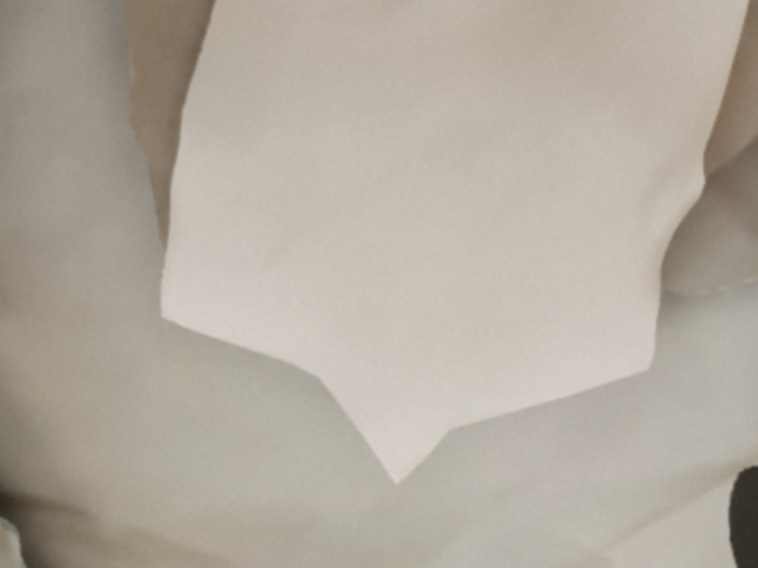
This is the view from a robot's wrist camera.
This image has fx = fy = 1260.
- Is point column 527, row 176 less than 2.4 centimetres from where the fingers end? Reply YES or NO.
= NO
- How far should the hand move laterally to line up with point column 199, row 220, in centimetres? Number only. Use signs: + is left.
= 1.1
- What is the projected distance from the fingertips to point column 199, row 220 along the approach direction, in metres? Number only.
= 0.029
